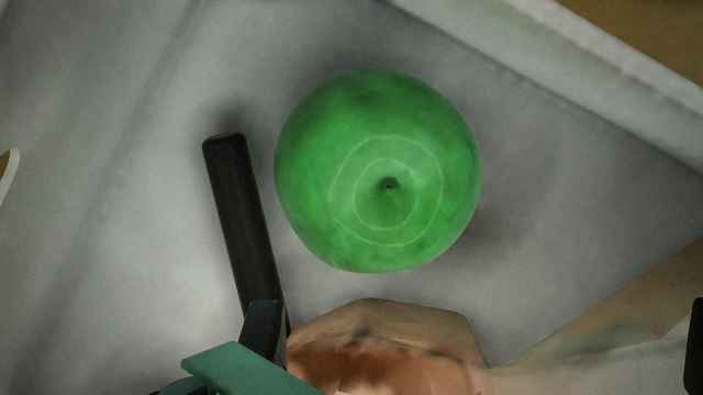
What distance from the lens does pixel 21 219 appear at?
0.25m

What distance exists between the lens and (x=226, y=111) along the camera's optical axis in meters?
0.32

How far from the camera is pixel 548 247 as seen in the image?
0.34 meters

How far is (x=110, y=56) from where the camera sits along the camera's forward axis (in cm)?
24.1

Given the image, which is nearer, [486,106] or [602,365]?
[602,365]

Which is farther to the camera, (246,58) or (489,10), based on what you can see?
(246,58)

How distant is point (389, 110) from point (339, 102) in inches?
0.71

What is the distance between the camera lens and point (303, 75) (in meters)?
0.31

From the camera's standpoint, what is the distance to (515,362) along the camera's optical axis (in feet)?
0.91

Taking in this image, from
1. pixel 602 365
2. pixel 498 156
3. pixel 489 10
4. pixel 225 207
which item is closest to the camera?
pixel 489 10

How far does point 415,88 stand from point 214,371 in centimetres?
17.4

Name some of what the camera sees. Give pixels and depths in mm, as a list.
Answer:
- green apple (406, 165): 250 mm
- black bar (258, 256): 311 mm

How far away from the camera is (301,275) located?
0.34 m

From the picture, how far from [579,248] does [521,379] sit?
90 millimetres

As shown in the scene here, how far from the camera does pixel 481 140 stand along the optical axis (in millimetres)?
323

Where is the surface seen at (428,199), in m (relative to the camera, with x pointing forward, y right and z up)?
(0.253, 0.026, -0.001)

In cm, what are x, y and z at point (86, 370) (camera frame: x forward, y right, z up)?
(34.6, -12.3, -8.0)

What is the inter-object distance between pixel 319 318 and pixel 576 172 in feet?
0.43
